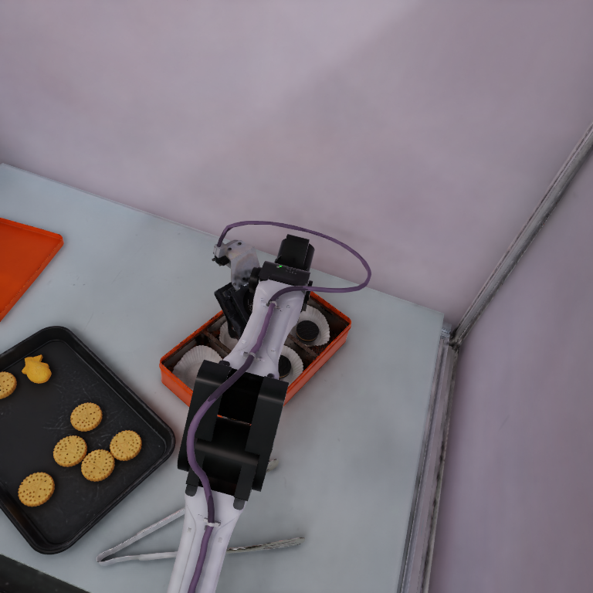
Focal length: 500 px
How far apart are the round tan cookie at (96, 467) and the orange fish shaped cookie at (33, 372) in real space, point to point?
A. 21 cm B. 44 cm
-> A
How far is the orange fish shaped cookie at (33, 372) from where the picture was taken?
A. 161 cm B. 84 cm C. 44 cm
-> B
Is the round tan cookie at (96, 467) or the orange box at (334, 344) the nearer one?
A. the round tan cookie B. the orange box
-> A
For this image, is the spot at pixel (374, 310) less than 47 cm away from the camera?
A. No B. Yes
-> A
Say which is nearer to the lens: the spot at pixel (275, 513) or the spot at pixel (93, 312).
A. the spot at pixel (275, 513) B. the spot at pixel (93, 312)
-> A
